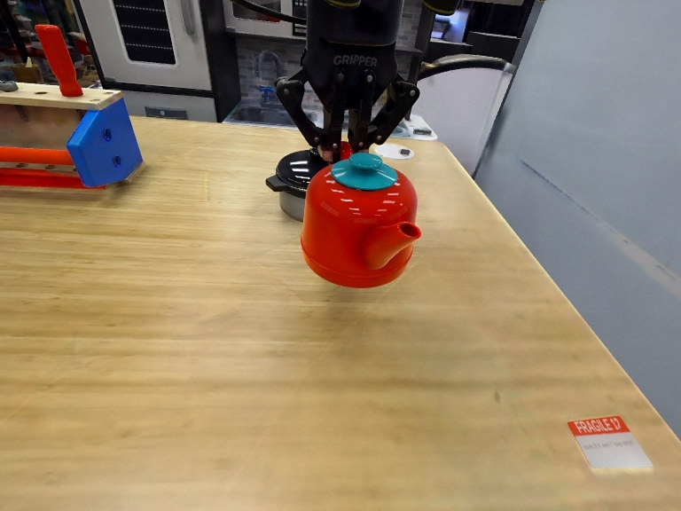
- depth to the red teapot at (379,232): 22.7 centimeters
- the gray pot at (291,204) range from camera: 44.8 centimeters
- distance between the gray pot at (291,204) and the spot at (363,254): 22.7 centimeters
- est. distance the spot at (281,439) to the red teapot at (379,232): 17.1 centimeters
